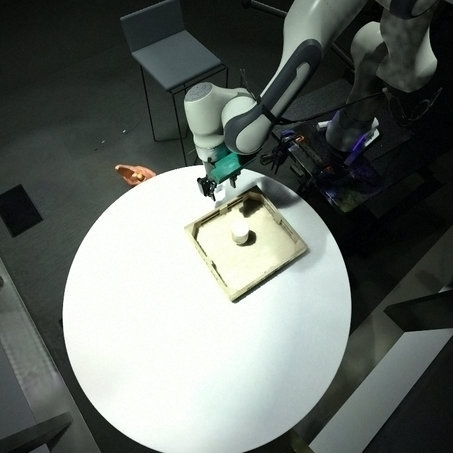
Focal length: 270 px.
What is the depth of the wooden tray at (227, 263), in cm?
89.3
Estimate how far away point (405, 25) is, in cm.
62.8
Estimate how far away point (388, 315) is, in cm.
181.9
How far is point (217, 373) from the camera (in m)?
0.751
